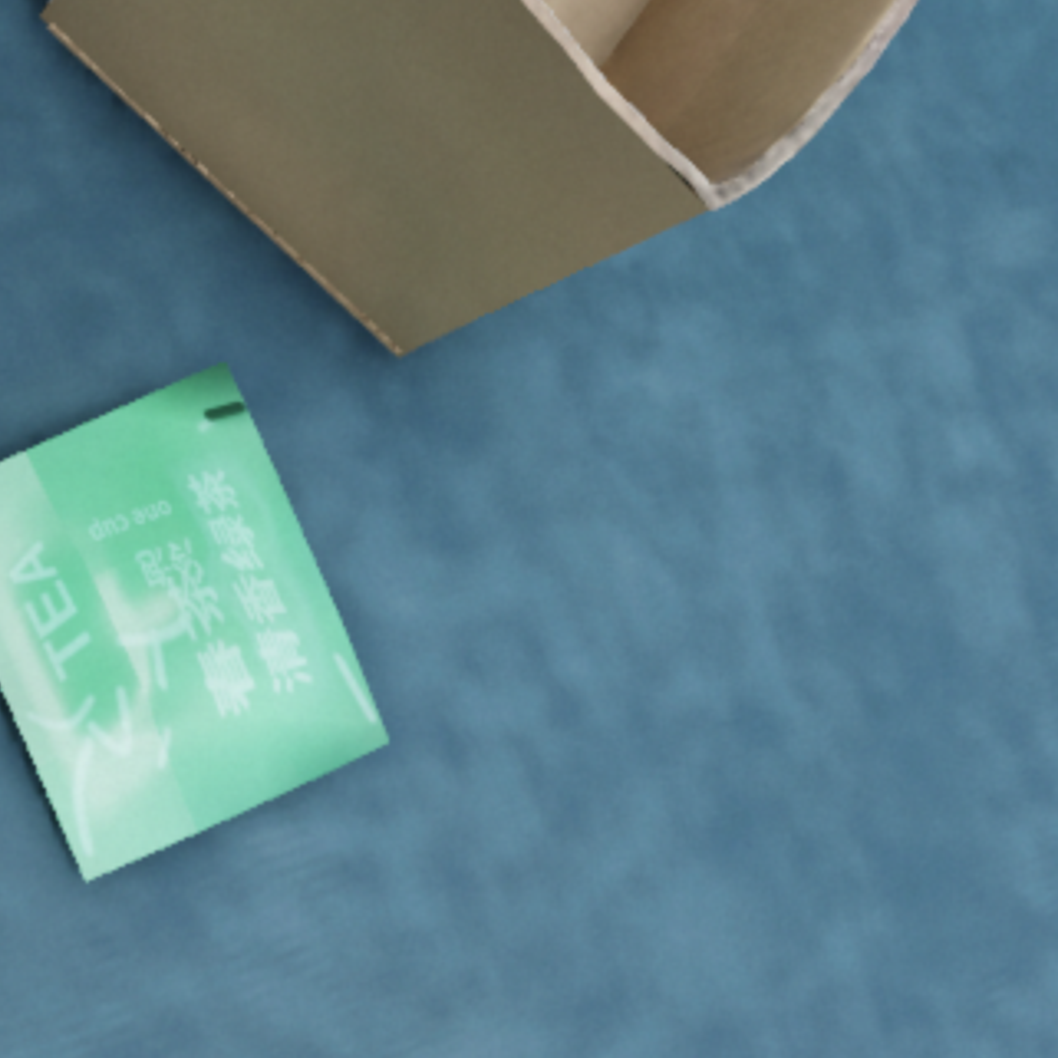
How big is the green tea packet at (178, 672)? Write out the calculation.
Physical span ≈ 10.1 cm
Opposite edges: (72, 431), (240, 811)
Span in the image = √((240 - 72)² + (811 - 431)²) = 415 px
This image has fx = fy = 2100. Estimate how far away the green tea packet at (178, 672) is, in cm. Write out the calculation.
Depth = focal length × physical span / span in the image = 2100 × 10.1 / 415 = 51.1 cm
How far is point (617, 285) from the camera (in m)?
0.581
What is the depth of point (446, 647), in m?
0.552
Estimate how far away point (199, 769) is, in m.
0.513
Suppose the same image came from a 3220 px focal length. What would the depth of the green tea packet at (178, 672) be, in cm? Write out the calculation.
Depth = focal length × physical span / span in the image = 3220 × 10.1 / 415 = 78.4 cm
